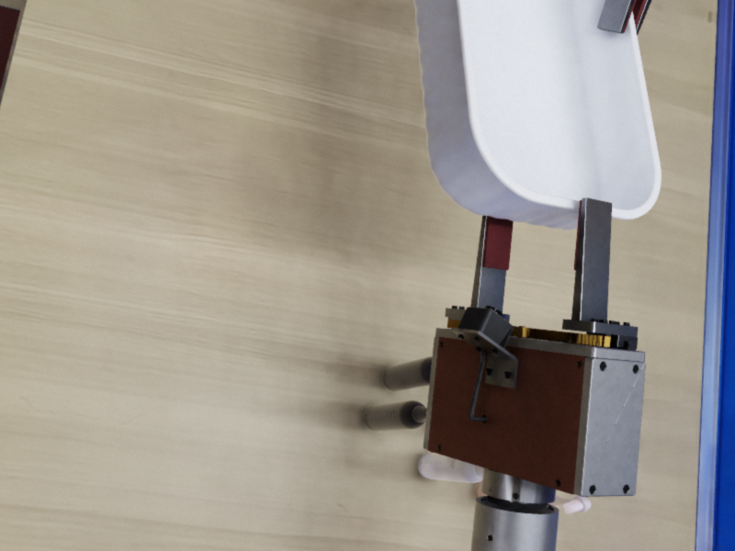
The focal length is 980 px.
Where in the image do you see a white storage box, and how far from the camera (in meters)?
(535, 101), 0.688 meters

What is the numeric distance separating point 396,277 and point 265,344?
14.7 cm

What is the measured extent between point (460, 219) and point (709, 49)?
39.2 cm

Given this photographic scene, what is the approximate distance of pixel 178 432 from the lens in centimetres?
89.5

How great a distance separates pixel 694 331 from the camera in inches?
41.63

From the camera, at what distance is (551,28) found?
723 millimetres

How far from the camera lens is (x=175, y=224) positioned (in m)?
0.923

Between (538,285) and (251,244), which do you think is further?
(538,285)

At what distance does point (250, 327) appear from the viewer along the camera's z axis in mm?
927

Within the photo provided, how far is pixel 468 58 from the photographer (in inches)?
22.72

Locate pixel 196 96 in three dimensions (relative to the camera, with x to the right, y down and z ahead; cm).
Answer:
(-16.7, -17.4, 94.8)

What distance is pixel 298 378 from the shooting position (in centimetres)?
93.1

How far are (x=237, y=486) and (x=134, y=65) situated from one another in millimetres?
407

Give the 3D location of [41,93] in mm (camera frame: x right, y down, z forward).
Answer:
(-302, -169, 909)

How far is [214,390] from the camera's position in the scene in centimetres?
90.9

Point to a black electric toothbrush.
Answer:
[421, 369]

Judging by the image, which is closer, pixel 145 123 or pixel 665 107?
pixel 145 123

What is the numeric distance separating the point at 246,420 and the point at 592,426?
0.439m

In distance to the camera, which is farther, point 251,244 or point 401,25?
point 401,25
